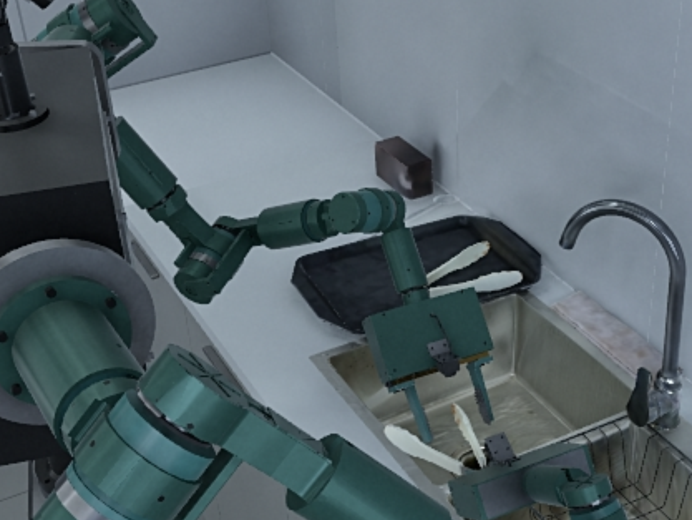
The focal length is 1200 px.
Query: Actual length of the dark brown box at (409,165), please.
A: 0.16 m
B: 1.04 m
C: 0.56 m
D: 0.30 m
Result: A
Query: Is the breadth of the dark brown box at (409,165) smaller than 0.2 m?
A: Yes
B: No
Result: A
Query: From where the camera stands, is the dark brown box at (409,165) or the grey tap lever at (643,414) closer?
A: the dark brown box
B: the grey tap lever
Result: B
Query: distance from camera to the grey tap at (666,397)?
A: 0.89 m
B: 1.76 m
C: 1.25 m
Result: B
